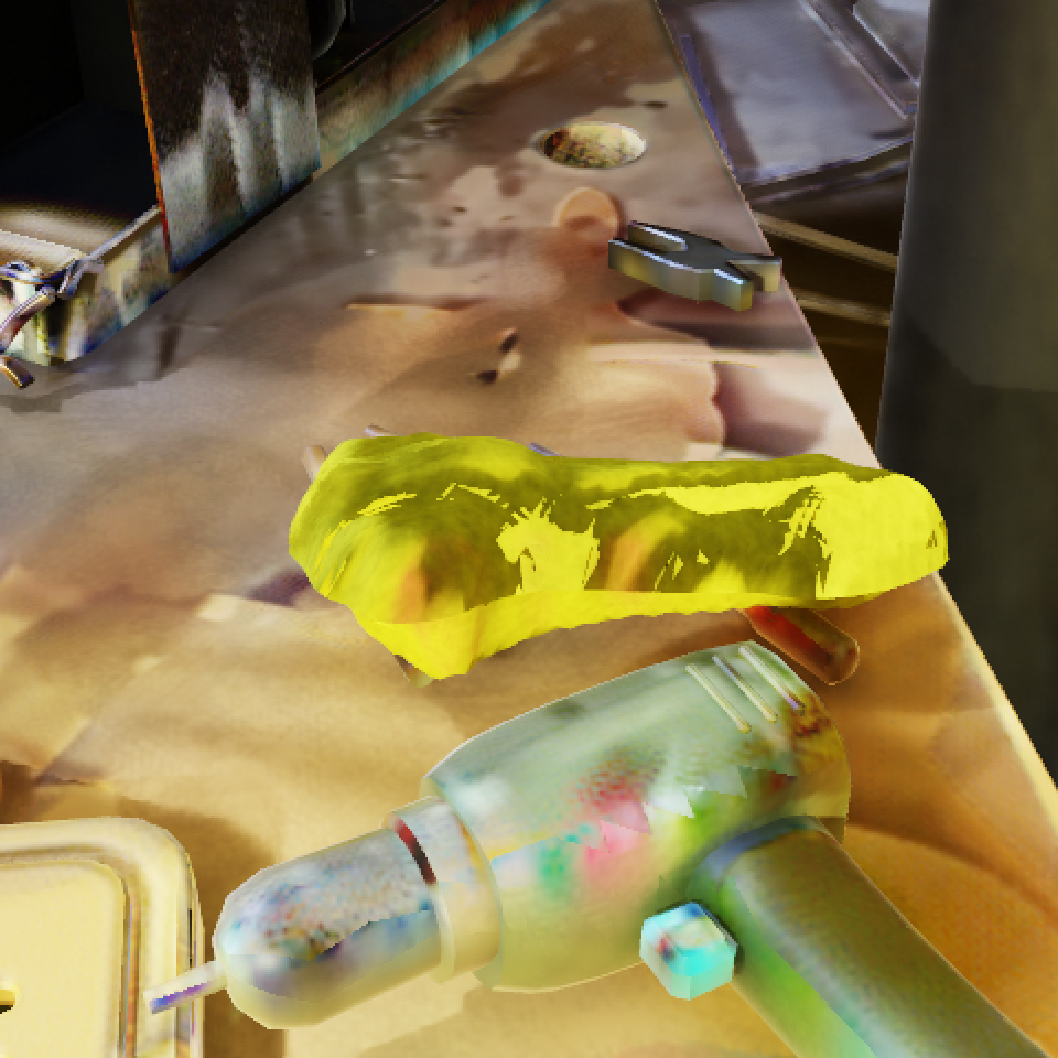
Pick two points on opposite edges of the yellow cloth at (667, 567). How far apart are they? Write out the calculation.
Real size ≈ 18.6 cm
Edges: (289, 547), (908, 581)
Size in pixels = √((908 - 289)² + (581 - 547)²) = 620 px
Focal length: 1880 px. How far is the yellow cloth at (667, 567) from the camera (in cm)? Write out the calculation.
Distance from the camera = focal length × real size / size in pixels = 1880 × 18.6 / 620 = 56.4 cm
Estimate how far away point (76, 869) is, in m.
0.479
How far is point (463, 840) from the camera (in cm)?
44.8
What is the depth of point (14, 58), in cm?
86.7
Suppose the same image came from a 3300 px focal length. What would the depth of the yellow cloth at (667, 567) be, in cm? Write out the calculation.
Distance from the camera = focal length × real size / size in pixels = 3300 × 18.6 / 620 = 99.0 cm
